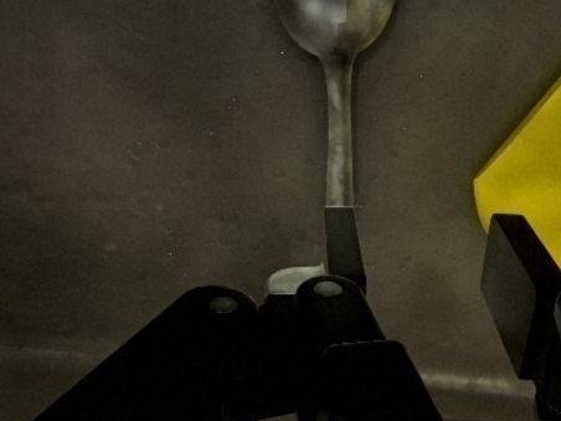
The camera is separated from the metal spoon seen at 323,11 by 21 centimeters.
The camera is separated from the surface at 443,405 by 28 centimeters.
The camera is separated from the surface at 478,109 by 24 centimeters.
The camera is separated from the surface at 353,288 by 13 centimeters.
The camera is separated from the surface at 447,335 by 28 centimeters.
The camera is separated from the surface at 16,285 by 27 centimeters.
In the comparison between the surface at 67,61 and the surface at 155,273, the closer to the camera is the surface at 67,61.
